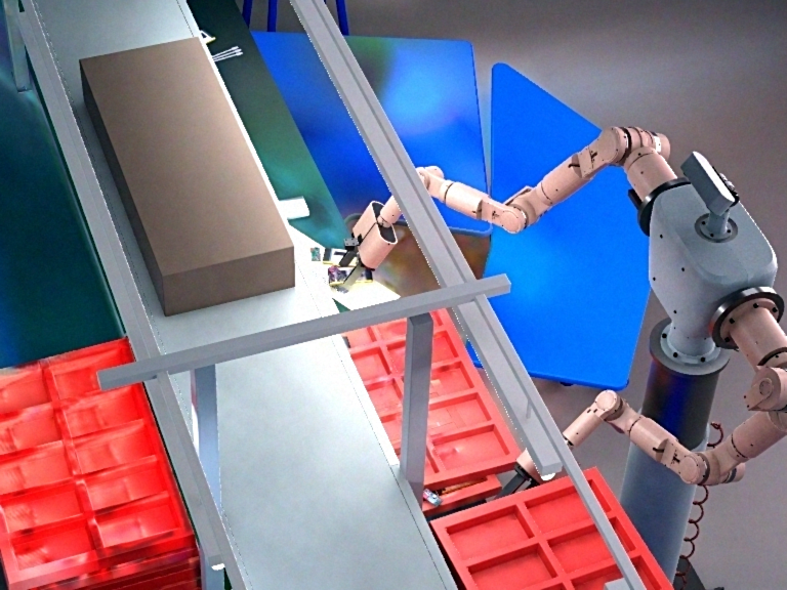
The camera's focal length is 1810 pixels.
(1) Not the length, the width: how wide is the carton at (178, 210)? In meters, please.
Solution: 0.32m.
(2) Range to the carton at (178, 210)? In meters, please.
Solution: 4.01m.
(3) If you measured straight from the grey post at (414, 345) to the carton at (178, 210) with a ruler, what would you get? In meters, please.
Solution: 0.88m.
